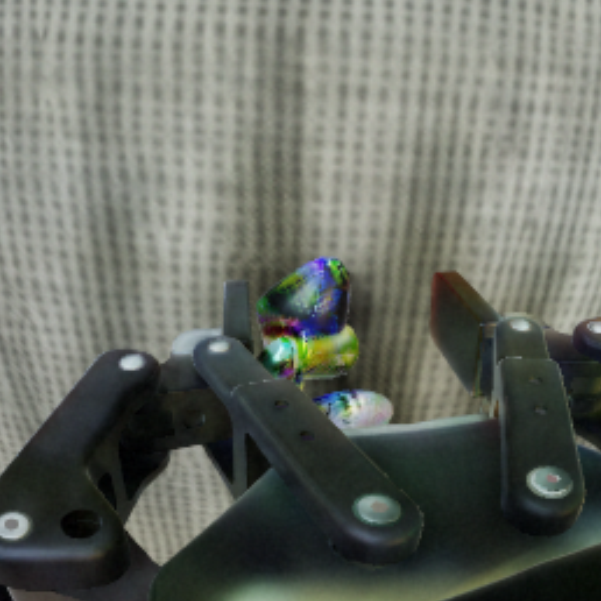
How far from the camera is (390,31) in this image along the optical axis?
0.503ft

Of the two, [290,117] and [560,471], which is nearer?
[560,471]

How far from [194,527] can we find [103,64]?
0.684ft

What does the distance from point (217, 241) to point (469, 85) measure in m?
0.095

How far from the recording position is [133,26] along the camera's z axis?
5.82 inches

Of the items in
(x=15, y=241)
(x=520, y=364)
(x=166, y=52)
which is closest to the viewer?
(x=520, y=364)

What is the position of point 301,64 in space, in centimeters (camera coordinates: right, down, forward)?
(0.1, -6.9, 15.6)

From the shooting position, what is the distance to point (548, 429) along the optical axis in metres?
0.086

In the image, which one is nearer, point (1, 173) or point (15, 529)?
point (15, 529)

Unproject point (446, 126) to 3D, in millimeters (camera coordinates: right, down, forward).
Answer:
(46, -53, 167)

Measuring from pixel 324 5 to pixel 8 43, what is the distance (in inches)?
3.96

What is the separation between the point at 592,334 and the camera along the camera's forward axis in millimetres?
119

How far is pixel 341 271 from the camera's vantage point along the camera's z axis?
0.173 m

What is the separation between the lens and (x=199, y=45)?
15.2 centimetres

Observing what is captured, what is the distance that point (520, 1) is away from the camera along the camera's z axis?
15.0 centimetres

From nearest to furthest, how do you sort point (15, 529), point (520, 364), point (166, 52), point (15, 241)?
point (15, 529) < point (520, 364) < point (166, 52) < point (15, 241)

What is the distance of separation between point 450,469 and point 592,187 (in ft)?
0.454

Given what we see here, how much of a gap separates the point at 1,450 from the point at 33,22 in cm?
18.8

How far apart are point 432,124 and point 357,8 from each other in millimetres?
43

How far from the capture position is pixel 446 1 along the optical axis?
0.491 ft

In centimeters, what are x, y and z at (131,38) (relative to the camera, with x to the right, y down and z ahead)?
(-5.1, -7.6, 14.9)

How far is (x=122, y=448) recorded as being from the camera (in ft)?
0.399
